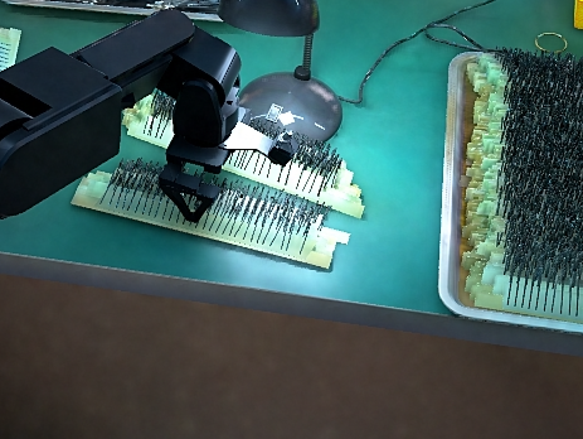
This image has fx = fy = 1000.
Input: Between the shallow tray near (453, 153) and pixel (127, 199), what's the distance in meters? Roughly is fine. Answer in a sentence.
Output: The real-world distance between the shallow tray near (453, 153) and pixel (127, 199) is approximately 0.4 m.
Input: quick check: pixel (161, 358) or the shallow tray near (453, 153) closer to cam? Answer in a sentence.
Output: Of pixel (161, 358) and the shallow tray near (453, 153), the shallower in depth is the shallow tray near (453, 153).
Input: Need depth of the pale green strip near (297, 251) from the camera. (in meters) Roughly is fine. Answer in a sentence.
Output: The distance between the camera and the pale green strip near (297, 251) comes out to 1.2 m.
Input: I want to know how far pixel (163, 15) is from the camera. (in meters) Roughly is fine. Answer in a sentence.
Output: The distance between the camera and pixel (163, 15) comes out to 1.0 m.
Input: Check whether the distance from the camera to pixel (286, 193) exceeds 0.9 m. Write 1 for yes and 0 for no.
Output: 1
